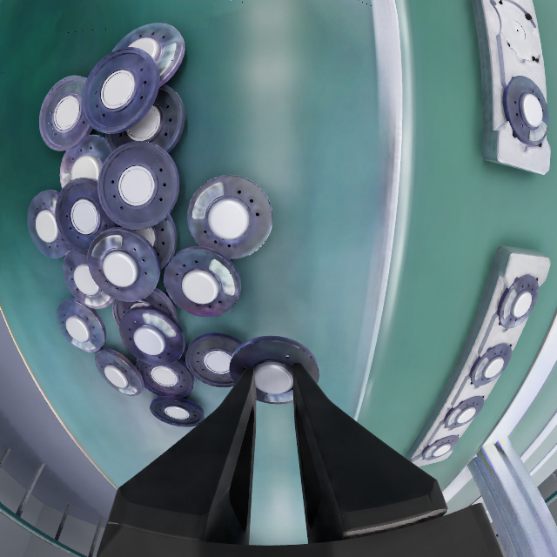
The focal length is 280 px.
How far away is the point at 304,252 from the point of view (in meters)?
0.130

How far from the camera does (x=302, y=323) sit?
145mm

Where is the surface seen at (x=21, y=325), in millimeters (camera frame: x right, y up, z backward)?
(-186, -34, -144)

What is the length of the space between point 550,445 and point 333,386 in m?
0.569

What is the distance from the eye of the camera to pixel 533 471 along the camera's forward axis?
0.347 metres

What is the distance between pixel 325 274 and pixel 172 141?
91mm

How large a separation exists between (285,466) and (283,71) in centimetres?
27.0

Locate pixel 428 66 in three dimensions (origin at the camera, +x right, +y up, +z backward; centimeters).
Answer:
(7.0, 9.8, -9.3)

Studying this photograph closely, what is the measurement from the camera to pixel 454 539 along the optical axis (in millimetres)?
26

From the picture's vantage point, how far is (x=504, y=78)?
81mm

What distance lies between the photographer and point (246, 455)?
87 millimetres

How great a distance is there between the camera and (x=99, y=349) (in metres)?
0.147

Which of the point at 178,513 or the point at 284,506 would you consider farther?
the point at 284,506

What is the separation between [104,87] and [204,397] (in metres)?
0.178

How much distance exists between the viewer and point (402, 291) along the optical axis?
141 millimetres

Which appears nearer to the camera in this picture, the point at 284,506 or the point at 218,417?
the point at 218,417

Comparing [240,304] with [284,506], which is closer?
[240,304]
